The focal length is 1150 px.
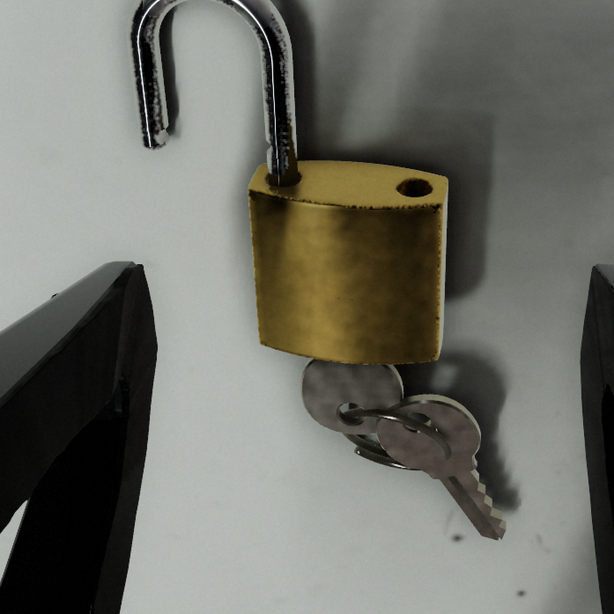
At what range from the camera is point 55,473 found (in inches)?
4.64

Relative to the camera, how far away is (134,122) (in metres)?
0.146

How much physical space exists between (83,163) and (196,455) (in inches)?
2.03

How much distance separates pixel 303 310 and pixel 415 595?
0.069 meters

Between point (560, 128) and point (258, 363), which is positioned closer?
point (560, 128)

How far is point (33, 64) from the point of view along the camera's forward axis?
14.3 cm

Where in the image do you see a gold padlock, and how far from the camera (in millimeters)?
(318, 291), 145 millimeters

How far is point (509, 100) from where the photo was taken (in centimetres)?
14.0

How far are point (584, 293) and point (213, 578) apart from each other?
81 millimetres

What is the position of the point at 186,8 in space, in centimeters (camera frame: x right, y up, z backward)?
(-1.4, 3.5, -13.7)

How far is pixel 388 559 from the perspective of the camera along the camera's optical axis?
0.190 metres

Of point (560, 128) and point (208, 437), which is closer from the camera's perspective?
point (560, 128)

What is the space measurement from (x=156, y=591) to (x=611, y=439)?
0.344ft

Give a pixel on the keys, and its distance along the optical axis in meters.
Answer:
[444,456], 0.166 meters

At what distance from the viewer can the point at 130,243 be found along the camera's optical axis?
15.7 cm

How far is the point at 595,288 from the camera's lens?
0.395 ft

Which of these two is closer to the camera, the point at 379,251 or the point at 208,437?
the point at 379,251

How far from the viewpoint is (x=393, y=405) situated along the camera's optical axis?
160 mm

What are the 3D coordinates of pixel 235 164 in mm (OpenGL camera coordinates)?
(-9, 18, -149)
